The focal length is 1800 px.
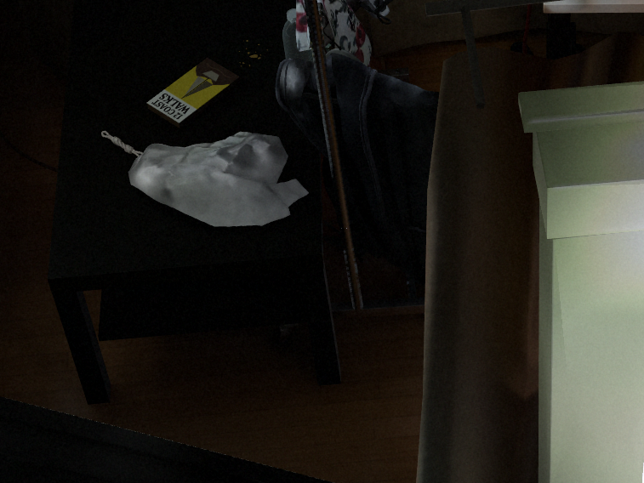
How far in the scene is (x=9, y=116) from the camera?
463.1 centimetres

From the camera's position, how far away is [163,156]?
3.776 meters

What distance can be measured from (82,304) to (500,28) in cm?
142.3

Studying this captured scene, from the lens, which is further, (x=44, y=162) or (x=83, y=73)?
(x=44, y=162)

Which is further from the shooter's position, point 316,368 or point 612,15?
point 612,15

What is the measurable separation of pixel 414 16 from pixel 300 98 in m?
1.005

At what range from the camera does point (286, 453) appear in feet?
12.779

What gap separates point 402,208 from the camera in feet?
12.498

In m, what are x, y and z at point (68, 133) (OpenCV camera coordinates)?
(-0.555, -0.238, 3.940)

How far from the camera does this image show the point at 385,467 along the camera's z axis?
12.632ft

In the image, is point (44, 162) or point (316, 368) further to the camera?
point (44, 162)

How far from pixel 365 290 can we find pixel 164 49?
71.8 cm

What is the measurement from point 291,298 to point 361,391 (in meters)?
0.276

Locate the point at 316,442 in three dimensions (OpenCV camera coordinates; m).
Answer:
(-0.013, 0.436, 3.906)

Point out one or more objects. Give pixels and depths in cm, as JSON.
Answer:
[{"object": "yellow book", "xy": [212, 77], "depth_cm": 398.0}, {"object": "white bag", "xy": [189, 175], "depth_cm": 370.5}]

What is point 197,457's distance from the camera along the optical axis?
2434 millimetres

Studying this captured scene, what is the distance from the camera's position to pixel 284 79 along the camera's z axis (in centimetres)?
363.2

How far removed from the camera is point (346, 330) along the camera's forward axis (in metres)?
4.093
